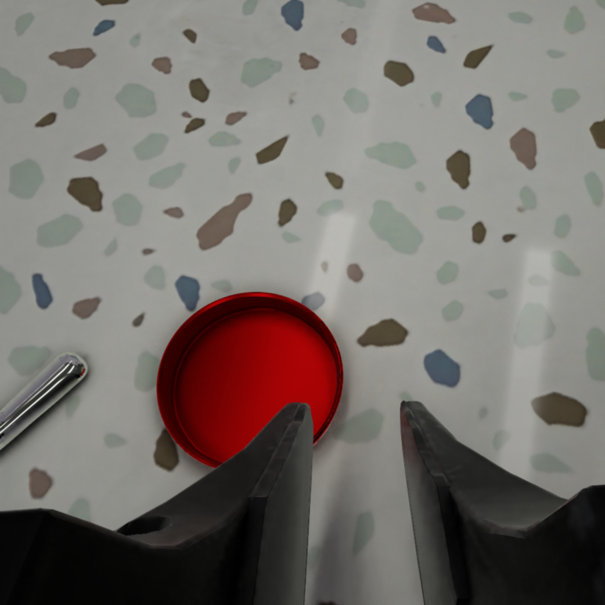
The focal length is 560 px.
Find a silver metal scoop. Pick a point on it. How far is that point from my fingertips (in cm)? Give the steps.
Where the fingertips would meet: at (351, 395), depth ≈ 14.6 cm
Silver metal scoop: at (40, 395), depth ≈ 20.1 cm
Forward = object depth − fingertip depth = 20.1 − 14.6 = 5.5 cm
Right of the fingertips ≈ -11.3 cm
Down from the fingertips ≈ 0.6 cm
Straight-line distance = √(forward² + right² + down²) = √(5.5² + (-11.3)² + 0.6²) = 12.6 cm
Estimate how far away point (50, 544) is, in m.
0.036
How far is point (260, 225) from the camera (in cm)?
23.2
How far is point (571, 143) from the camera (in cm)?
24.6
